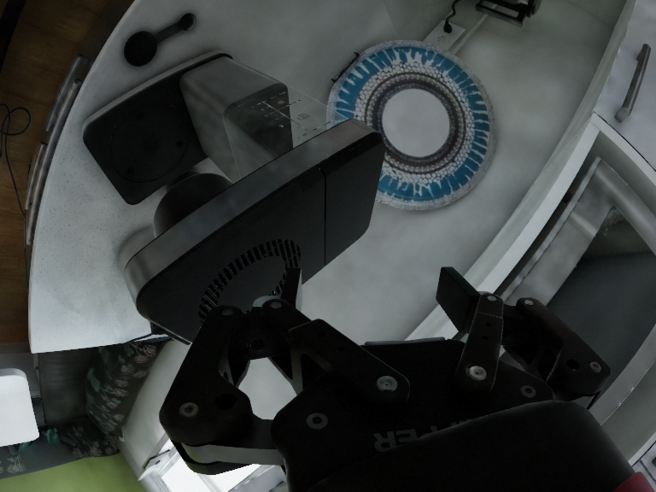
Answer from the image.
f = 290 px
- Is it the spot at pixel <288, 32> or the spot at pixel <207, 68> that's closer to the camera?
- The spot at pixel <207, 68>.
- Based on this photo, what's the distance between the spot at pixel <215, 227> and the black measuring spoon at <143, 52>? (Unit: centimeters)
- Roughly 33.4cm.
- From this vantage point, how far off is the black measuring spoon at <143, 52>? (Unit: centimeters)
- Roughly 28.3cm.
- How much more remote from the camera is the spot at pixel <364, 42> than the spot at pixel <215, 227>? (Unit: centimeters)
- Roughly 37.9cm.
- Compute the norm of the vector from the spot at pixel <364, 42> to the spot at pixel <288, 32>. (Unit: centimeters)
- Roughly 23.0cm.
- How far is the spot at pixel <92, 219> from me, looking through this camera? (Unit: centimeters)
- Roughly 39.4cm.
- How much distance separates the camera from the spot at pixel <489, 220>? (Unit: centimeters)
- Roughly 63.0cm.
